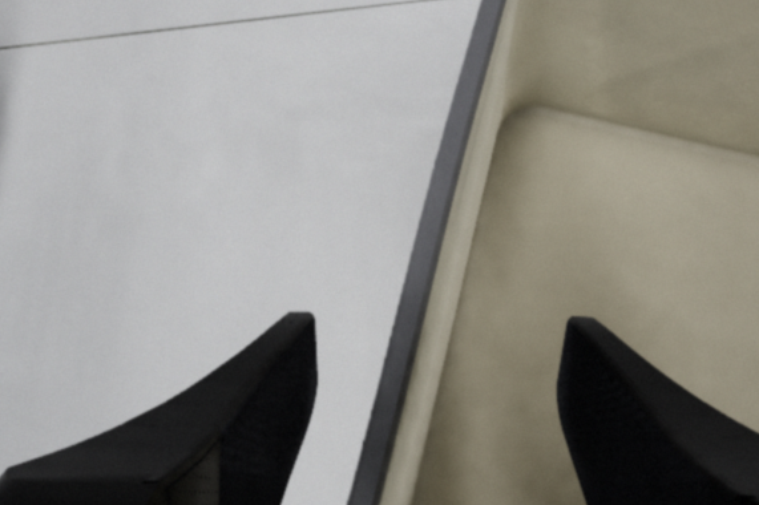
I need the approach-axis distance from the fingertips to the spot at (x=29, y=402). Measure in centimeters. 15.6
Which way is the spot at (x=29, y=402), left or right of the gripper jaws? left
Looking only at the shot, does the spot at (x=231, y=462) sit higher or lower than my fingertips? lower
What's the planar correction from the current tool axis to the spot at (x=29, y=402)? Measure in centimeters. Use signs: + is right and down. [-24.6, 14.8]
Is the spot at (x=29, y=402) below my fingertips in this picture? yes
